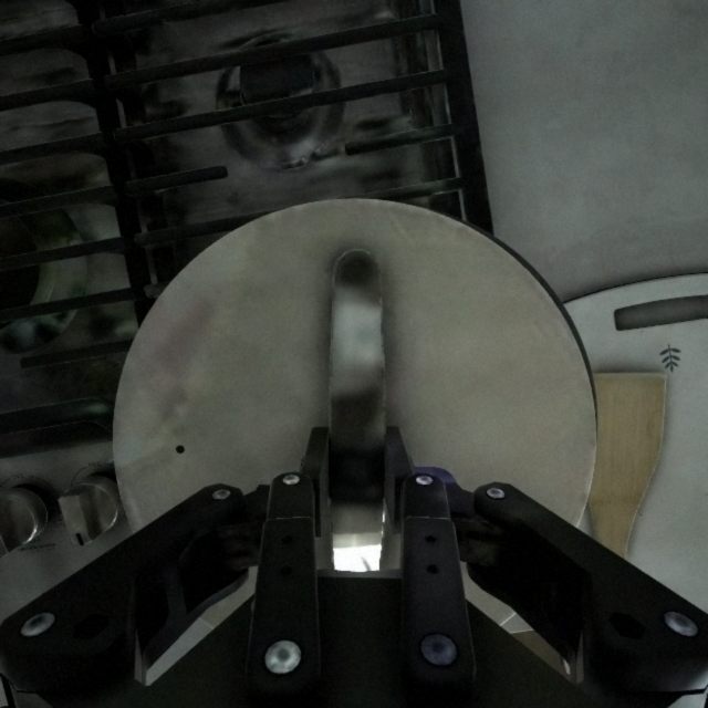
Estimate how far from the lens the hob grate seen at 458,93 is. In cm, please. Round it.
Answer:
31 centimeters.
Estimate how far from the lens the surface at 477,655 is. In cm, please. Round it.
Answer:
8 centimeters.
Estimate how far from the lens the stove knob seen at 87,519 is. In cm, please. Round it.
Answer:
33 centimeters.
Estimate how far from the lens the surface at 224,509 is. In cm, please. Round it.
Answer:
12 centimeters.
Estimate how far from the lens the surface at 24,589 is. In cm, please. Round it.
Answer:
38 centimeters.
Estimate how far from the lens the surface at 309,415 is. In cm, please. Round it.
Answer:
19 centimeters.
